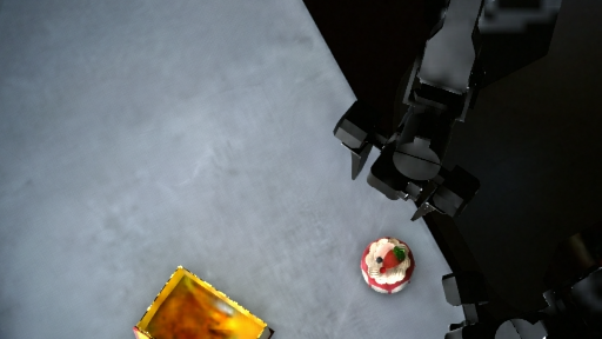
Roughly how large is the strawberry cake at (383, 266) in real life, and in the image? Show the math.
Physical size ≈ 6.7 cm
Endpoints: (363, 274), (412, 256)
Size in pixels = √((412 − 363)² + (274 − 256)²) = 52 px
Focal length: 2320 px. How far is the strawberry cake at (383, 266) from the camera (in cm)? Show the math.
Depth = focal length × physical size / size in pixels = 2320 × 6.7 / 52 = 298.9 cm
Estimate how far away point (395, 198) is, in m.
2.79
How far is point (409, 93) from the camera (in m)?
2.73
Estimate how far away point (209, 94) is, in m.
3.02
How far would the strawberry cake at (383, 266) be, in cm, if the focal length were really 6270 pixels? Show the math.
Depth = focal length × physical size / size in pixels = 6270 × 6.7 / 52 = 807.9 cm
